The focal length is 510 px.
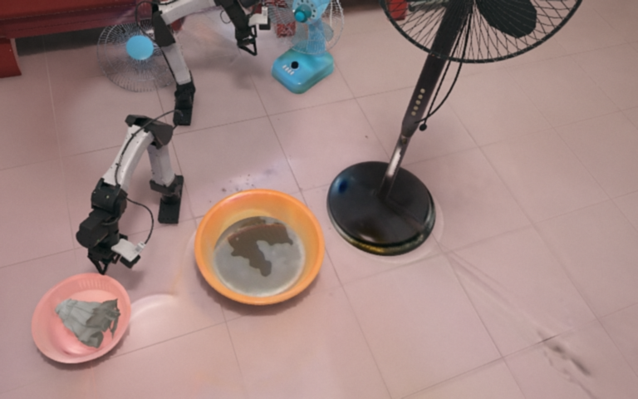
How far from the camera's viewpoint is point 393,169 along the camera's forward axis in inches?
67.05

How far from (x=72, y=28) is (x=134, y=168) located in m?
0.983

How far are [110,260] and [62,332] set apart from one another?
0.991 ft

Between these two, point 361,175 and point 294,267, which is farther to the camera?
point 361,175

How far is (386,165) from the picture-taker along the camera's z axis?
1983mm

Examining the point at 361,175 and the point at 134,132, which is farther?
the point at 361,175

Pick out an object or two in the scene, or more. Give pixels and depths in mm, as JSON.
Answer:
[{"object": "wire fan guard", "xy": [138, 46], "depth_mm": 2083}, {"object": "grey cloth", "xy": [85, 319], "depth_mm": 1505}, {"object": "orange basin", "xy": [268, 233], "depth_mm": 1764}, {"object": "small blue electric fan", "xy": [292, 70], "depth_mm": 2211}]

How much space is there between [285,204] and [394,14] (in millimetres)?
1313

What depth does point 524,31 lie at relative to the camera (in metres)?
1.068

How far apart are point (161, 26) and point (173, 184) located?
52.7 cm

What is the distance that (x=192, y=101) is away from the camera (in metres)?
2.067

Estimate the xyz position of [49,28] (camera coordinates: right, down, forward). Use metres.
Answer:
(-1.062, -0.673, 2.004)

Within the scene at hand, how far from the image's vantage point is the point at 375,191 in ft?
6.182

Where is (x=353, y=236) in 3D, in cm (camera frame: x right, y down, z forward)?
(12.2, 13.1, 179.8)

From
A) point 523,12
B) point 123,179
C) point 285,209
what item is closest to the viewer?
point 523,12

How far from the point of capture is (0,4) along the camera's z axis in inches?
74.17

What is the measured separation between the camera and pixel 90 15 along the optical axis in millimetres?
2016

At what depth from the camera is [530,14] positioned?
1.038 metres
